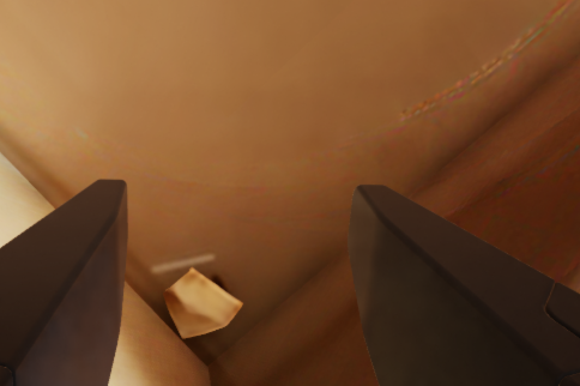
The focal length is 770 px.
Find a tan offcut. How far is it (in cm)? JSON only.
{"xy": [193, 294], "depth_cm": 21.4}
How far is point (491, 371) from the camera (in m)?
0.069
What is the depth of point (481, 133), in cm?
20.6
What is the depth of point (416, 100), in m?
0.205
